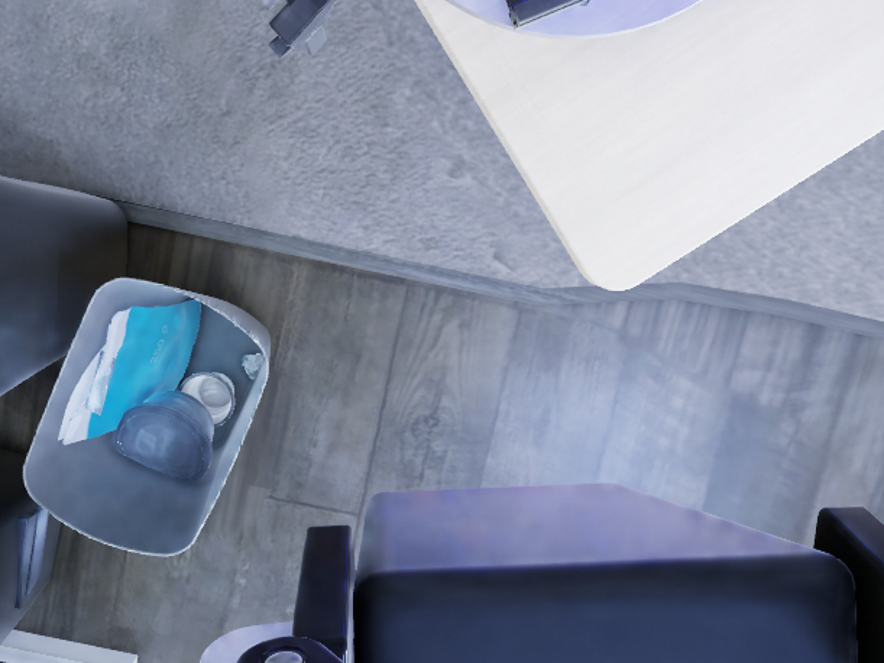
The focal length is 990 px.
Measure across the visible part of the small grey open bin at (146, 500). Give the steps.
True size ≈ 20.9 cm
Opposite edges: (56, 377), (238, 452)
Size in the image = √((238 − 56)² + (452 − 377)²) = 197 px
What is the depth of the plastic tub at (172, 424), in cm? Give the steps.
True size ≈ 11.2 cm
Opposite edges: (124, 412), (212, 448)
Size in the image = √((212 − 124)² + (448 − 412)²) = 95 px
Depth = focal length × true size ÷ size in the image = 990 × 11.2 ÷ 95 = 116.7 cm
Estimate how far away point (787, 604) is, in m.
0.143
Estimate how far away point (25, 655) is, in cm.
134.5
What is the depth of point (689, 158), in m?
0.558
